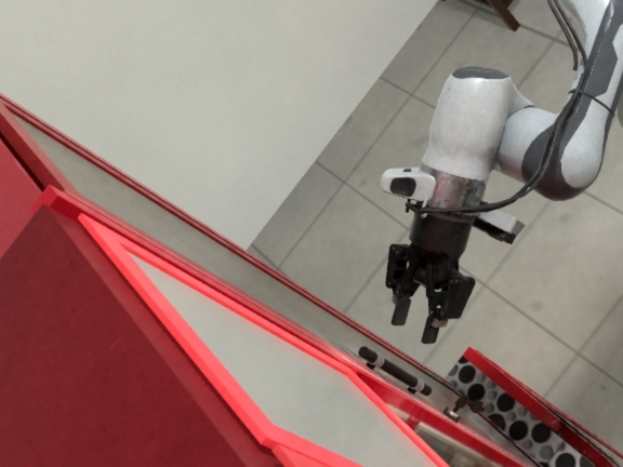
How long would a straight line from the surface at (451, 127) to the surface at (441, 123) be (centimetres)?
Approximately 1.5 centimeters
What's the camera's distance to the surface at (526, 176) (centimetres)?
Approximately 118.4 centimeters
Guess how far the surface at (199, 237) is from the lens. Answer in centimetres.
Approximately 131.2 centimeters
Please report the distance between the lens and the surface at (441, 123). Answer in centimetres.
Approximately 119.4 centimeters
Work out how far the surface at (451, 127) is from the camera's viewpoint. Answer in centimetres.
Approximately 118.4 centimeters
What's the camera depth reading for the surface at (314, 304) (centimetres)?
Approximately 154.2 centimeters
